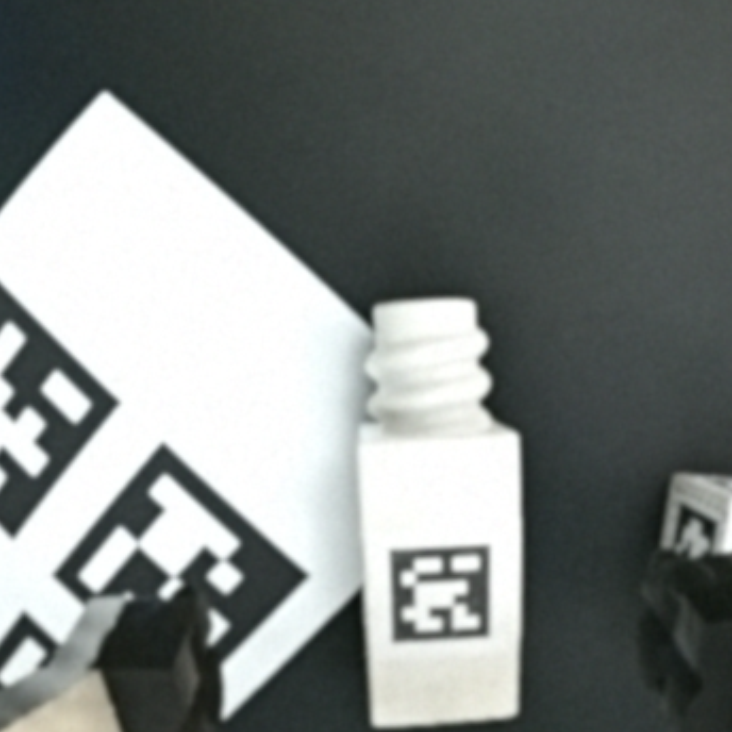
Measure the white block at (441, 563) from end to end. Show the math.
Physical span ≈ 8.4 cm
Edges: (430, 300), (449, 720)
Span in the image = √((449 - 430)² + (720 - 300)²) = 420 px
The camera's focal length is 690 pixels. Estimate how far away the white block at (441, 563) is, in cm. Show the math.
Depth = focal length · physical span / span in the image = 690 · 8.4 / 420 = 13.8 cm
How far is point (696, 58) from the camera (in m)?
0.142
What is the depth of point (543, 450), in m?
0.157
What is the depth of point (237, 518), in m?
0.159
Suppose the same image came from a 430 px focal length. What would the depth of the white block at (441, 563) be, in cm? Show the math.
Depth = focal length · physical span / span in the image = 430 · 8.4 / 420 = 8.6 cm
